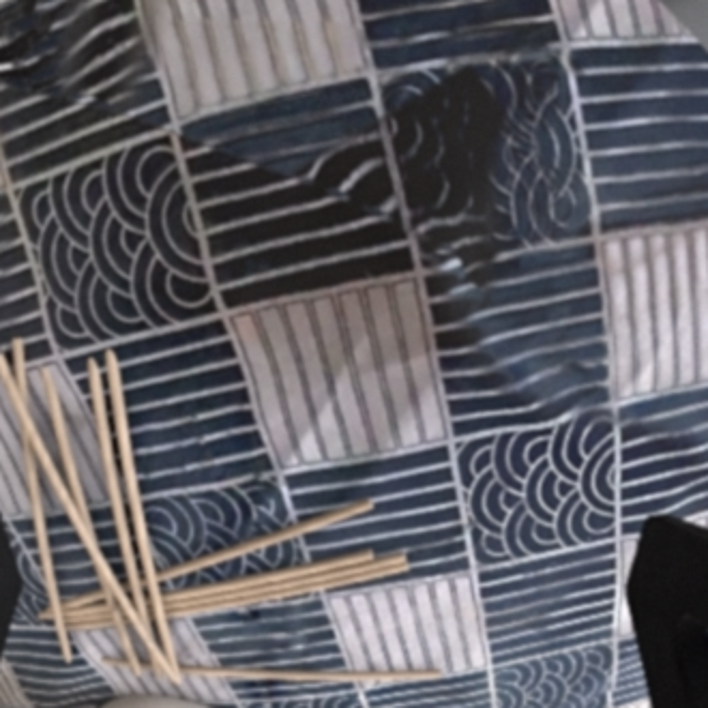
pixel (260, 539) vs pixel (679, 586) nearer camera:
pixel (679, 586)
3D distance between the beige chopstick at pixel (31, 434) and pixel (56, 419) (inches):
0.6
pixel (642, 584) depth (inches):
2.8
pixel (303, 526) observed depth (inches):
10.6
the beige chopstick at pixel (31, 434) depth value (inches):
9.7
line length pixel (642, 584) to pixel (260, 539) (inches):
8.8
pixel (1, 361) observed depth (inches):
9.3
